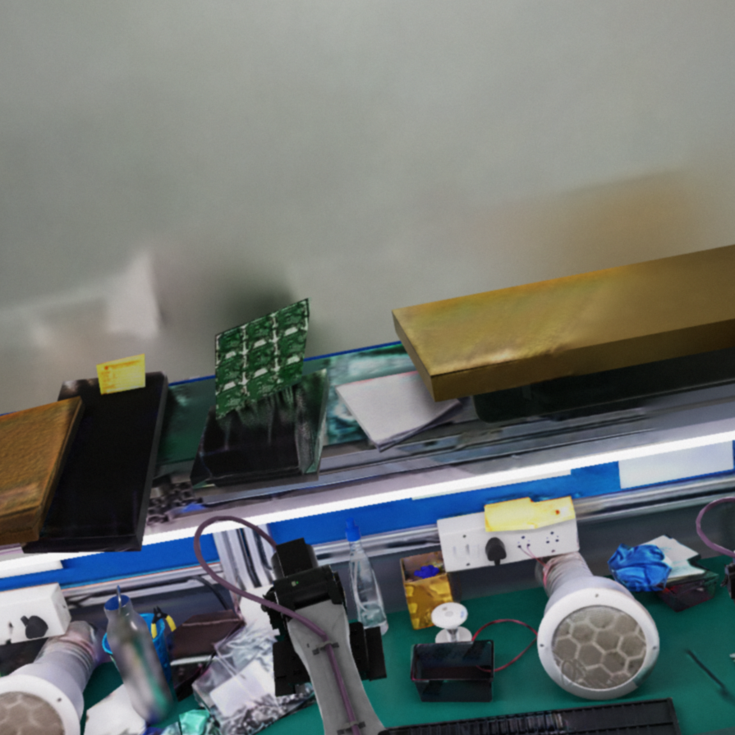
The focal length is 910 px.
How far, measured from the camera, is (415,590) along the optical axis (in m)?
1.713

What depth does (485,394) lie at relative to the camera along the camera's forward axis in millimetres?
1209

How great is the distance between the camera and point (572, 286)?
1.304m

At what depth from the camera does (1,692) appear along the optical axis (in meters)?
1.519

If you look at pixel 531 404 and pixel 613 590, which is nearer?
pixel 531 404

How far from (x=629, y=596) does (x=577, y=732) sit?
22.7cm

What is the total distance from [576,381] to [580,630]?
0.497 meters

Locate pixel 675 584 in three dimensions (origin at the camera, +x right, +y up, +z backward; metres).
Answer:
(0.559, -0.393, -1.650)

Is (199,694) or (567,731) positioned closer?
(567,731)

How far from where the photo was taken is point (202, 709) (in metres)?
1.637

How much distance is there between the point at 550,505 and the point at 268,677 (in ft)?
1.979

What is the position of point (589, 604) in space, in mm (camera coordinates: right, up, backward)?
(356, -382, -1462)

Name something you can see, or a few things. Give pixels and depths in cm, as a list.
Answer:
- shelf carton (536,316): 122.3 cm

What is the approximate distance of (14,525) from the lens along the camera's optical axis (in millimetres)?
1118

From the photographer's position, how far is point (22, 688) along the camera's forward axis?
4.978 feet

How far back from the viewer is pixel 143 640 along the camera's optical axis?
1587 millimetres

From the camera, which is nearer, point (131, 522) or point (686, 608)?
point (131, 522)

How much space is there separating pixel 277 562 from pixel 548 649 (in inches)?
23.36
